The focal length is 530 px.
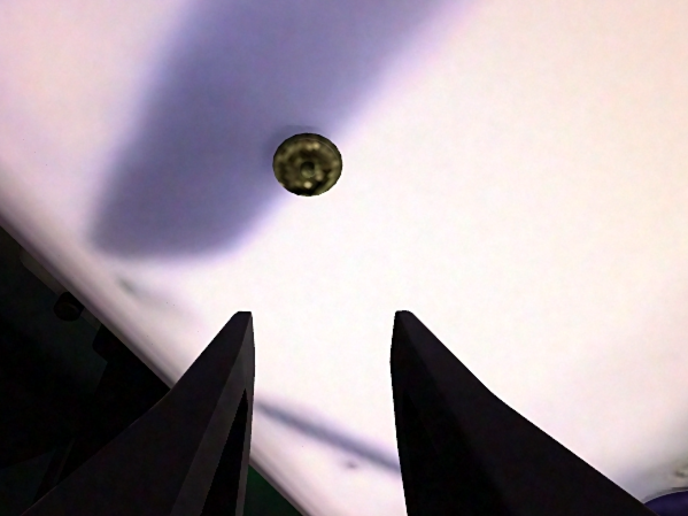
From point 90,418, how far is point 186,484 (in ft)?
2.37

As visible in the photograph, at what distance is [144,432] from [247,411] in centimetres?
3.5

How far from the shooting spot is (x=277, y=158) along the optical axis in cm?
14.1

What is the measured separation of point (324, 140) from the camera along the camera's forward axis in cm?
13.9

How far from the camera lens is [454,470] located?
0.225 feet

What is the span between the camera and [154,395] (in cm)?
66.7

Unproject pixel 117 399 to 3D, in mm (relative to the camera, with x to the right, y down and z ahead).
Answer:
(-293, 182, 681)

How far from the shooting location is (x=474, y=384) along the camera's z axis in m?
0.08

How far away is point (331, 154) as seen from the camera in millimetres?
141

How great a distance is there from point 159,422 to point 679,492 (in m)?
0.27

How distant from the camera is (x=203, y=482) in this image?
64mm

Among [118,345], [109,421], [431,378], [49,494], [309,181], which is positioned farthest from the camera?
[118,345]

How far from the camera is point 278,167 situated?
0.467ft

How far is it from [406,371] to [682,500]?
0.730 feet

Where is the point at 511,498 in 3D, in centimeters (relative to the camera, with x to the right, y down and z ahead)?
(1.6, 2.3, 5.4)

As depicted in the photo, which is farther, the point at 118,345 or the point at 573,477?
the point at 118,345

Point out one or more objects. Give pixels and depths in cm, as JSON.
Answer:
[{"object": "metal button", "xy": [301, 172], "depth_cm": 14.1}]

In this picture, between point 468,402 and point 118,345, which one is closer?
point 468,402
